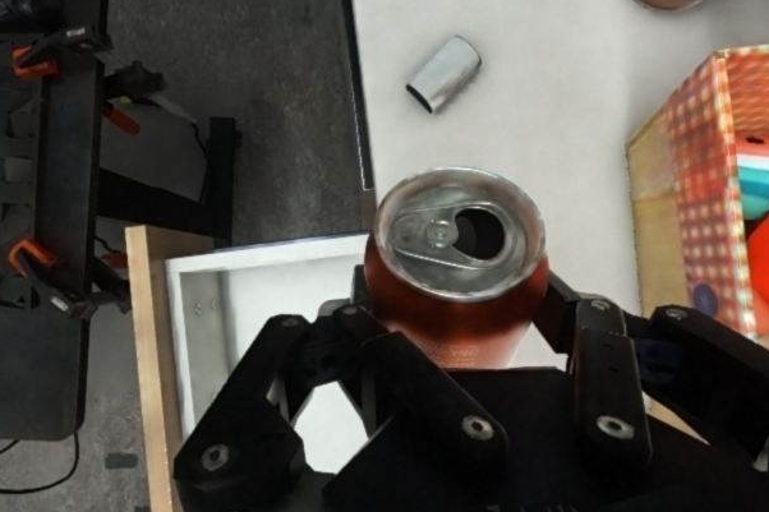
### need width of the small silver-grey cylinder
2.9 cm.

